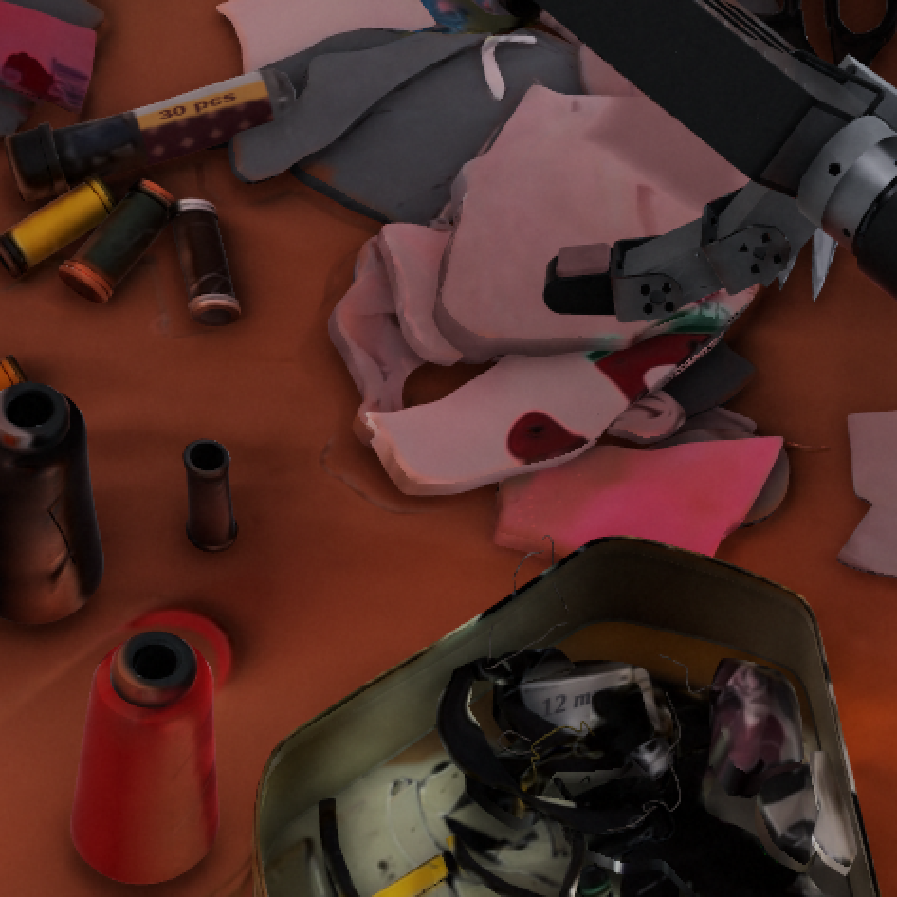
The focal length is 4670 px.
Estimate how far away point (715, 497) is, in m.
1.899
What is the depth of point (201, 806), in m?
1.767
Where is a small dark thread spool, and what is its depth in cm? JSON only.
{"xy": [211, 524], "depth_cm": 187.6}
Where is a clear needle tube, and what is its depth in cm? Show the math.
Position in the image: (260, 105)
Edges: (59, 160), (295, 91)
Apparent size = √((295 - 59)² + (160 - 91)²) = 246 px
Physical size ≈ 10.6 cm
Depth = focal length · physical size / apparent size = 4670 · 10.6 / 246 = 201.2 cm
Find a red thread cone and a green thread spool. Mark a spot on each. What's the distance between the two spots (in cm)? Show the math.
Red thread cone: at (118, 799), depth ≈ 174.6 cm
Green thread spool: at (99, 256), depth ≈ 196.4 cm
Difference across the image ≈ 20.4 cm
Depth difference = 196.4 - 174.6 = 21.8 cm
Distance = √(difference across the image² + depth difference²) = √(20.4² + 21.8²) = 29.9 cm
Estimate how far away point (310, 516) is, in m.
1.903
